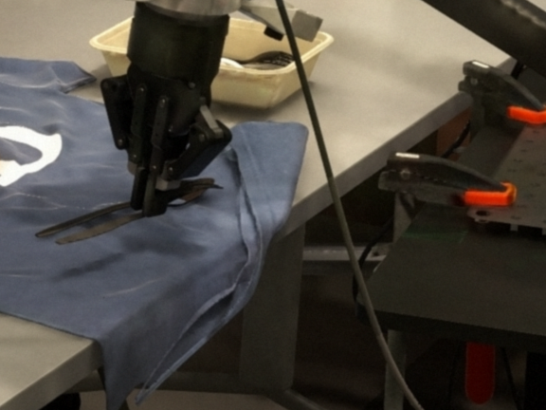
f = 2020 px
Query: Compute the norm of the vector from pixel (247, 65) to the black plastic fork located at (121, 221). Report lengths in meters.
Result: 0.52
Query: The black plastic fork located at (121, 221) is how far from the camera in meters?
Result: 1.63
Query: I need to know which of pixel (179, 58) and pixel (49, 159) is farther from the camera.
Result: pixel (49, 159)
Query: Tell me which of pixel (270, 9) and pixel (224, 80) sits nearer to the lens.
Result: pixel (270, 9)
